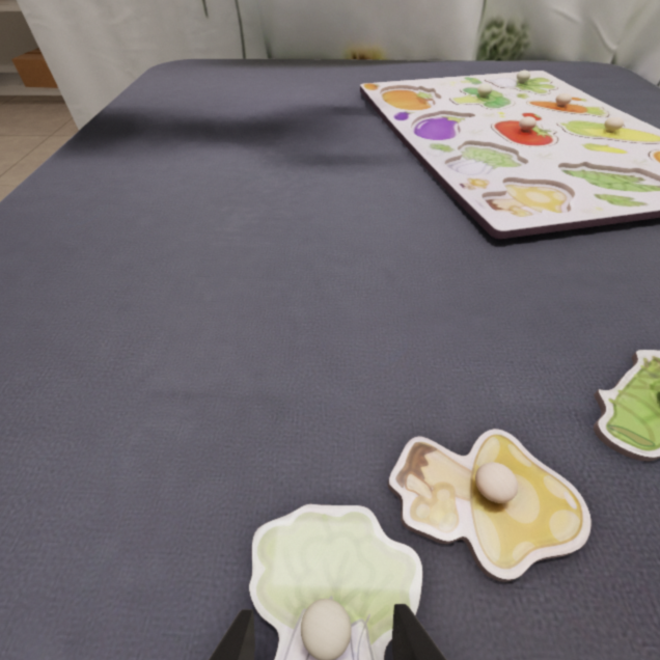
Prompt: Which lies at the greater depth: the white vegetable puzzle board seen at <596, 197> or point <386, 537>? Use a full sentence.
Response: Looking at the white vegetable puzzle board seen at <596, 197> and point <386, 537>, the one further back is the white vegetable puzzle board seen at <596, 197>.

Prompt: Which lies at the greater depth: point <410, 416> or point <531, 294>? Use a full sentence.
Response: Looking at point <410, 416> and point <531, 294>, the one further back is point <531, 294>.

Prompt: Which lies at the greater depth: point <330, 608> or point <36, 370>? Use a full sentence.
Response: Looking at point <330, 608> and point <36, 370>, the one further back is point <36, 370>.

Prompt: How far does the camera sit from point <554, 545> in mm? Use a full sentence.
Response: The range from the camera to point <554, 545> is 124 millimetres.

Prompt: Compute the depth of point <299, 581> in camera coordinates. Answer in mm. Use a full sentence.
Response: In this image, the depth of point <299, 581> is roughly 114 millimetres.

